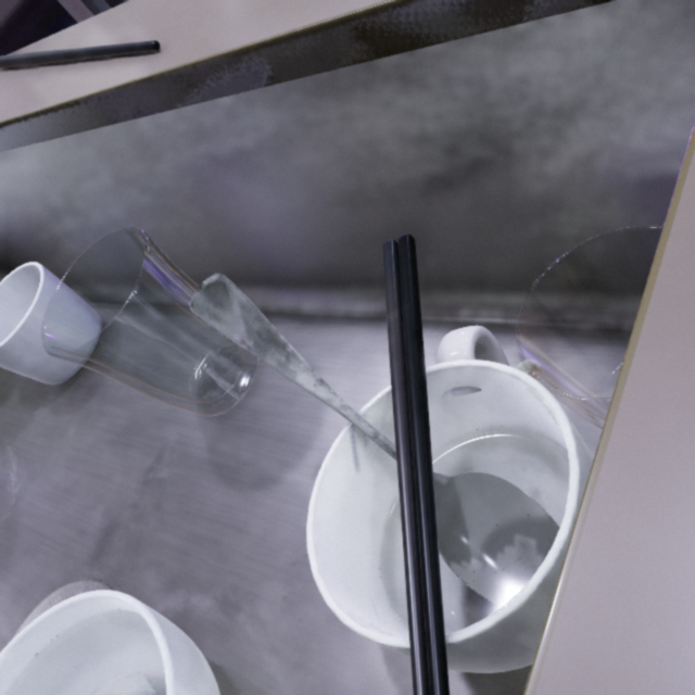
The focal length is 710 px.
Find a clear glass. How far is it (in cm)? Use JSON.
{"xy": [116, 288], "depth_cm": 45.2}
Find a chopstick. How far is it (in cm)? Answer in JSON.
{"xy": [436, 680], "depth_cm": 20.8}
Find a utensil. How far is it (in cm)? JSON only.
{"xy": [262, 338], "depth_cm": 30.3}
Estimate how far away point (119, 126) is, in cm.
40.4
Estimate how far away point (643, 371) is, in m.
0.117
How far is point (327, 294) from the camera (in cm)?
45.9
